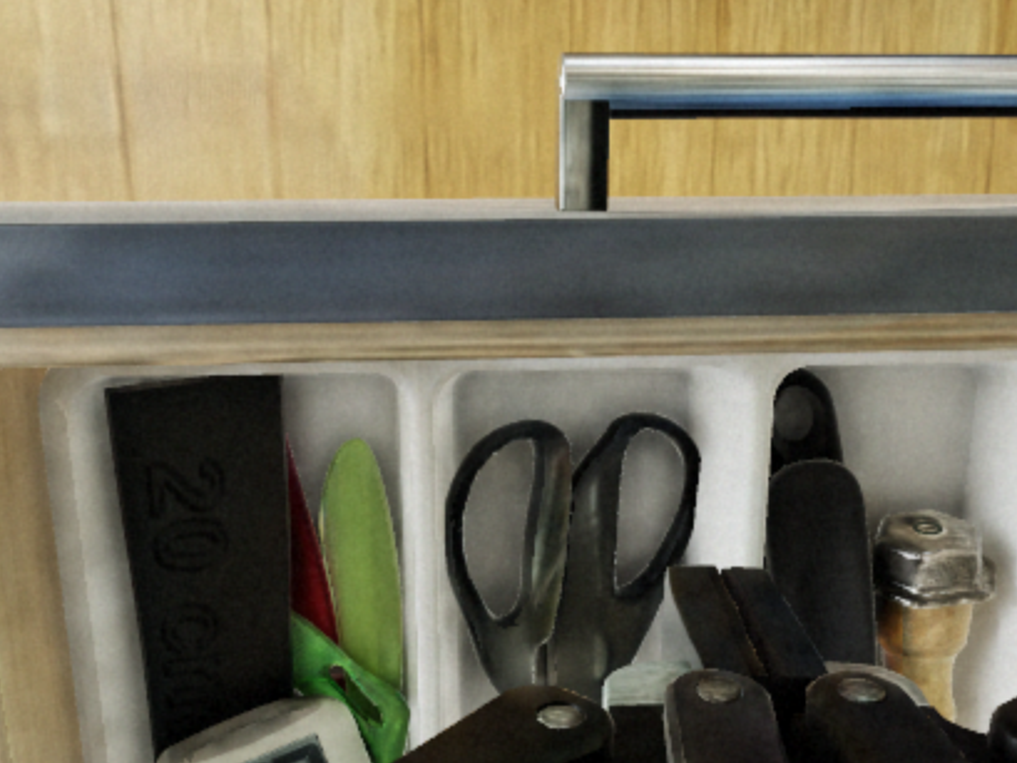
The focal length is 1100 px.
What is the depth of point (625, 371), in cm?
34.0
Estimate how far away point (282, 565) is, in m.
0.332
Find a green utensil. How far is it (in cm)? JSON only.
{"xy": [351, 515], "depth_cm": 34.0}
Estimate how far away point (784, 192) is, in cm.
106.8
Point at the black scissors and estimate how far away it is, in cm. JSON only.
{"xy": [543, 632], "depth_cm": 33.8}
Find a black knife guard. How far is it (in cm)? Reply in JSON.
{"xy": [222, 610], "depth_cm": 33.0}
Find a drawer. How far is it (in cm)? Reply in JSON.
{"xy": [598, 257], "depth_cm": 21.9}
